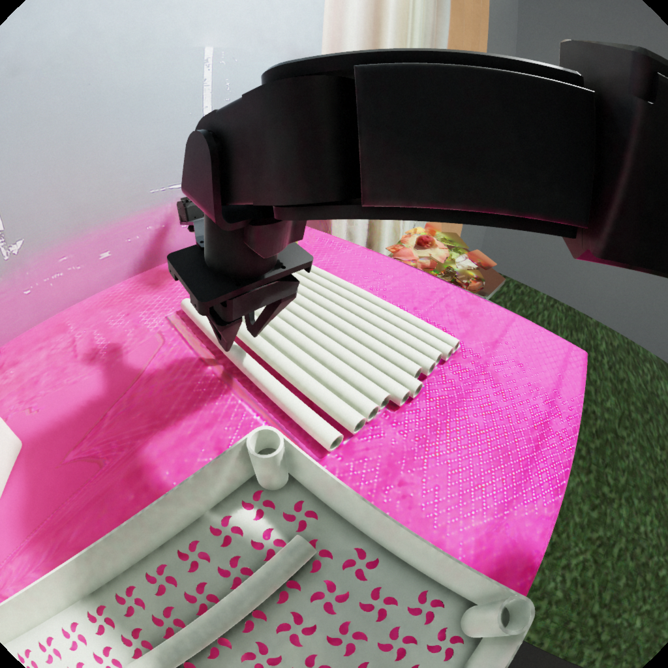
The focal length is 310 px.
- nearer the camera, the white plastic tube at pixel (321, 434) or the white perforated tray at pixel (364, 525): The white perforated tray
- sensor-to-spot at pixel (197, 481) distance: 6.7 inches
- measured distance the white plastic tube at pixel (321, 434) to the white perforated tray at pixel (364, 525): 3.2 inches
- the spot at pixel (494, 186) depth from viewpoint: 4.0 inches
